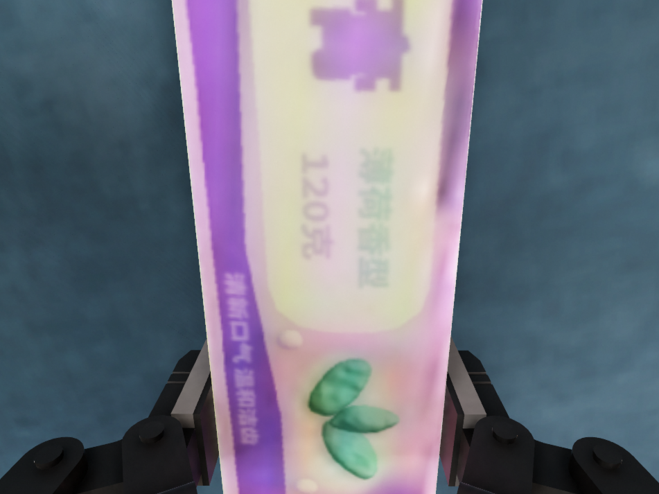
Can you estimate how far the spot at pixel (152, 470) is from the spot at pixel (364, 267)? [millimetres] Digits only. 58
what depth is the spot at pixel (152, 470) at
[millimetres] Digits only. 89
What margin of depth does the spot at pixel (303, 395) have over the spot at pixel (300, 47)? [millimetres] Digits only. 28
